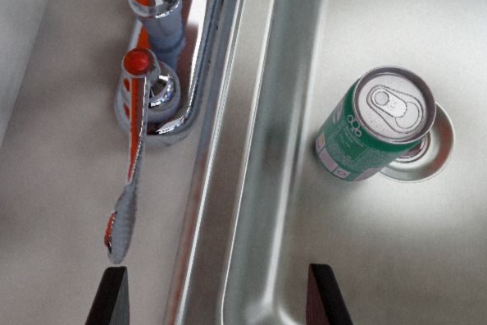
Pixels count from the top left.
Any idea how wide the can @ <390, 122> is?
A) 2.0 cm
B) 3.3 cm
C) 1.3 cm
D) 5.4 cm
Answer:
D
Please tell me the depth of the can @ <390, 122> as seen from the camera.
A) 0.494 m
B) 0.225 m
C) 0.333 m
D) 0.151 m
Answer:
C
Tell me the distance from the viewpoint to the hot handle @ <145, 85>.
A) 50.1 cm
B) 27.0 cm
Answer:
B
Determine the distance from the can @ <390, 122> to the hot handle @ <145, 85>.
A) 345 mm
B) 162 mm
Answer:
B
